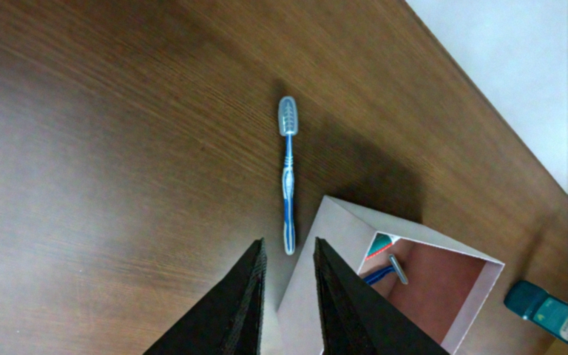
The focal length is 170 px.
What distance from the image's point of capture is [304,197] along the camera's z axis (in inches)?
8.70

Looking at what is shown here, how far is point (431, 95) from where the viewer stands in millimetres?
232

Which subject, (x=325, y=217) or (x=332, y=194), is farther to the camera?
(x=332, y=194)

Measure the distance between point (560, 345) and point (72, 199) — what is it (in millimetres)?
1173

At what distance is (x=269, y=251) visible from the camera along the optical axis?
0.743 ft

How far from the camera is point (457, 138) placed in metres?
0.259

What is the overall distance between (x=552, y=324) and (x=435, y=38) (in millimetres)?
574

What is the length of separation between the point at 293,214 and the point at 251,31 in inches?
7.92

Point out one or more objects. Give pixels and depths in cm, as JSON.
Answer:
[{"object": "teal mouthwash bottle", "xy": [533, 310], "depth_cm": 35.9}, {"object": "blue razor", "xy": [376, 276], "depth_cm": 26.7}]

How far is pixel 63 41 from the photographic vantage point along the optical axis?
14.0 centimetres

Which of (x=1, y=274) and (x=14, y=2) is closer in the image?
(x=14, y=2)

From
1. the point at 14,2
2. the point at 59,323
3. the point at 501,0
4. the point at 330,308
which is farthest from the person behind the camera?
the point at 59,323

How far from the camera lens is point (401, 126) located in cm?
23.2

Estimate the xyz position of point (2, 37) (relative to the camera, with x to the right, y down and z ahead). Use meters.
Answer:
(-0.212, -0.106, 0.132)

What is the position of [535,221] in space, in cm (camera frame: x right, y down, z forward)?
(51.4, 9.0, 35.7)

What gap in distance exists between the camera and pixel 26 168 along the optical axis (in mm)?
152

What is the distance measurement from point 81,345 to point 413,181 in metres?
0.461

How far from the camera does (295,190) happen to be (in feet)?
0.709
